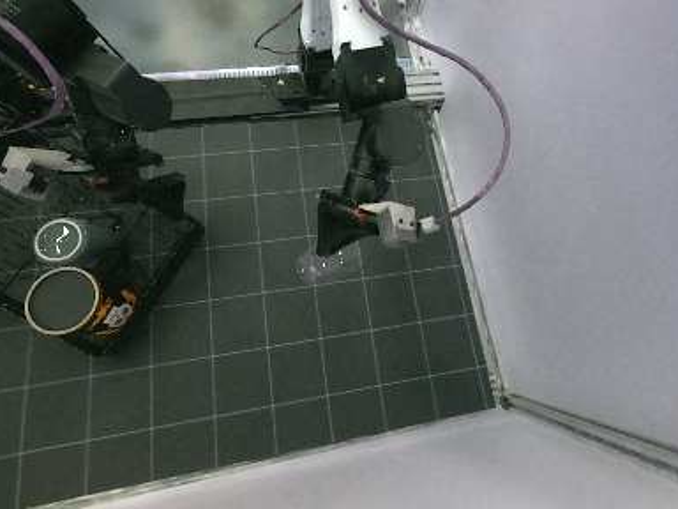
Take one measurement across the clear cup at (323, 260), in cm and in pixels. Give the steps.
Real size: about 11.5 cm
Edge pixels: (296, 272), (358, 245)
Size in pixels = sqrt((358 - 296)^2 + (272 - 245)^2) = 68 px
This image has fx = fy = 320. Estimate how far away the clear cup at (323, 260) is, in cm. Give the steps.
Distance = focal length * real size / size in pixels = 320 * 11.5 / 68 = 54.1 cm
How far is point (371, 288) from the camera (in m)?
0.673
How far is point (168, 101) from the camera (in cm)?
37.0
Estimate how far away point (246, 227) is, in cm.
67.8
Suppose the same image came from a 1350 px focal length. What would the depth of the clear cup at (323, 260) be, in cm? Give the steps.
Distance = focal length * real size / size in pixels = 1350 * 11.5 / 68 = 228.3 cm
